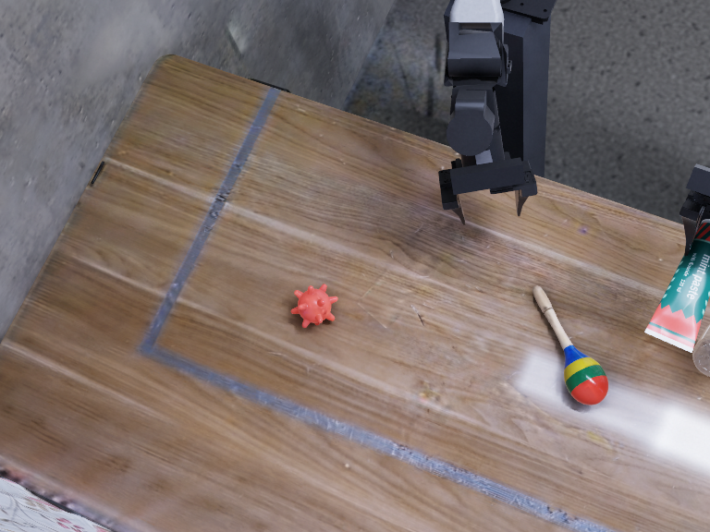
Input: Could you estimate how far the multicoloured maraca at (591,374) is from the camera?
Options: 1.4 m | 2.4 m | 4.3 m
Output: 1.4 m
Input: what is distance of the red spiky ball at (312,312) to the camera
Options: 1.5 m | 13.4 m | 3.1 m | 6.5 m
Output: 1.5 m
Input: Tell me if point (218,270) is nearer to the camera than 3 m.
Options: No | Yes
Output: Yes
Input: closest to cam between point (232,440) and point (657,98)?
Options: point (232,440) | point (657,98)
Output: point (232,440)
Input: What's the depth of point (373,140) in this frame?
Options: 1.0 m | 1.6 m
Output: 1.6 m
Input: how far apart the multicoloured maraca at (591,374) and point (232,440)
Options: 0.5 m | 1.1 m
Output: 0.5 m
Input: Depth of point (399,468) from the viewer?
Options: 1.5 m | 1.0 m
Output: 1.5 m
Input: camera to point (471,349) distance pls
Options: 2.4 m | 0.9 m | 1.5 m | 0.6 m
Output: 1.5 m
